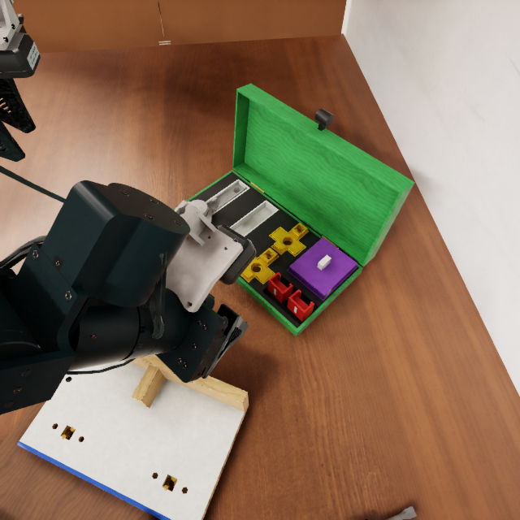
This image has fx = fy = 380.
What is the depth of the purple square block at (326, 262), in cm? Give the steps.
Physical span: about 7.1 cm
Edges: (304, 285), (339, 250)
Span in pixels = sqrt((339 - 304)^2 + (285 - 250)^2) = 49 px
Depth = focal length * physical span / span in pixels = 380 * 7.1 / 49 = 55.1 cm
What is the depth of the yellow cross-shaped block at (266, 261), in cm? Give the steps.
Physical span: about 4.6 cm
Edges: (255, 276), (275, 252)
Span in pixels = sqrt((275 - 255)^2 + (276 - 252)^2) = 31 px
Depth = focal length * physical span / span in pixels = 380 * 4.6 / 31 = 56.4 cm
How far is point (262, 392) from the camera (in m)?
0.45
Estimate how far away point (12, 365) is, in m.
0.18
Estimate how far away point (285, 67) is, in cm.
82.2
